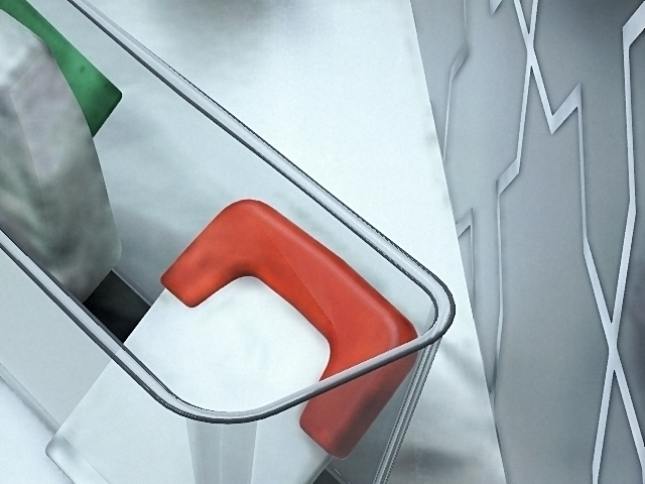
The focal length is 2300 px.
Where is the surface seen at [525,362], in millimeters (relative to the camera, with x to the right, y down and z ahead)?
(46, 27, 522)

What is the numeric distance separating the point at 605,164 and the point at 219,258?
136 mm

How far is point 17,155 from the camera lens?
53.9 cm

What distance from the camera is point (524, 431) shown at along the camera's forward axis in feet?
1.719

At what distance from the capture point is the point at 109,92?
0.575 metres

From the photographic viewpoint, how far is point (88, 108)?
571 millimetres

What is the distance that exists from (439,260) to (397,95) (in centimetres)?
8.3

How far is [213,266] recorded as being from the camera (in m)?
0.541

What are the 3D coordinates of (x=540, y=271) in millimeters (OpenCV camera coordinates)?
(48, 6, 501)

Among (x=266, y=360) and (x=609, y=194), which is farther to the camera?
(x=266, y=360)

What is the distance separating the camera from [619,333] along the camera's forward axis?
42.0 centimetres

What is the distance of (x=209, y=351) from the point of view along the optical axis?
53.6cm

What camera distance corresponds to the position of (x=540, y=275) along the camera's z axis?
1.644ft

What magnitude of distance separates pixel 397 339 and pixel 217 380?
0.050 meters

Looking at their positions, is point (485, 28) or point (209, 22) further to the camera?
point (209, 22)

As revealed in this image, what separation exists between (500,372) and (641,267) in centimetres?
16.1

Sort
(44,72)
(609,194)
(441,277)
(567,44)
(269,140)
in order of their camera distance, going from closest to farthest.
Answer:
(609,194)
(567,44)
(44,72)
(441,277)
(269,140)

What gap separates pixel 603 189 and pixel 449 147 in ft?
0.698

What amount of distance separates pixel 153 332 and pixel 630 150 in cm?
17.2

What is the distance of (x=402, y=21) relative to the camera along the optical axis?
72.5 cm

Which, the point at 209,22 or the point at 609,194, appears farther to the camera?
the point at 209,22

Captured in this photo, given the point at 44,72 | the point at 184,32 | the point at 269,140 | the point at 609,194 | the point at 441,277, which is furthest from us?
the point at 184,32

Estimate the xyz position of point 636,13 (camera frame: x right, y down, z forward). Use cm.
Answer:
(5.5, -4.0, 40.3)
